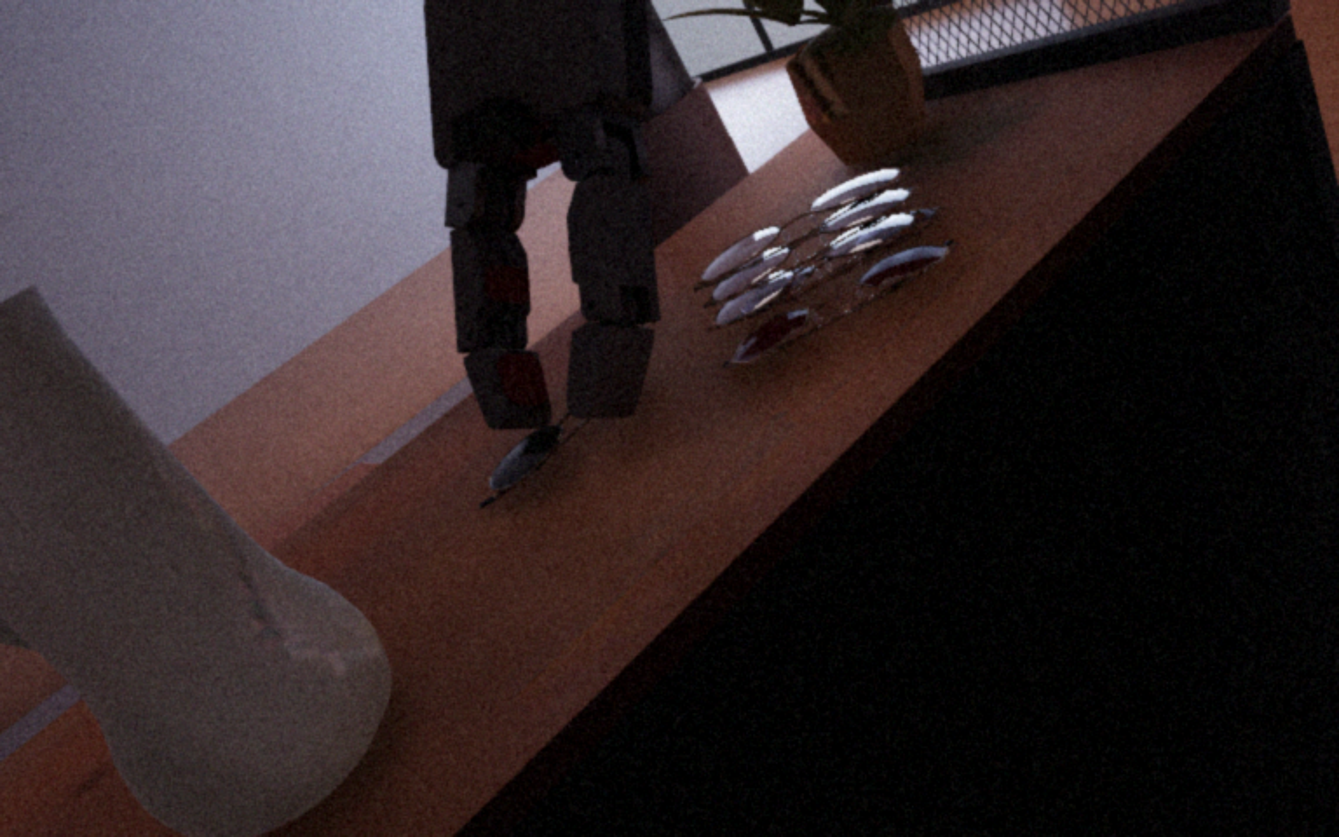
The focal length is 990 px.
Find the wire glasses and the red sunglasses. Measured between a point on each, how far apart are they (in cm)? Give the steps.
Wire glasses: at (757, 304), depth ≈ 51.3 cm
Red sunglasses: at (900, 262), depth ≈ 49.5 cm
Offset in the image plane ≈ 7.2 cm
Depth offset = 51.3 − 49.5 = 1.8 cm
Straight-line distance = √(offset in the image plane² + depth offset²) = √(7.2² + 1.8²) = 7.4 cm
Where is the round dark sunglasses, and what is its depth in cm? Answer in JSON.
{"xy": [541, 449], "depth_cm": 52.5}
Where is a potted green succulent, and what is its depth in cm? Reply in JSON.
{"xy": [879, 81], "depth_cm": 66.6}
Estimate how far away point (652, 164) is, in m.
1.10
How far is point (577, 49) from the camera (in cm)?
50.0
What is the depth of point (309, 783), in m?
0.37
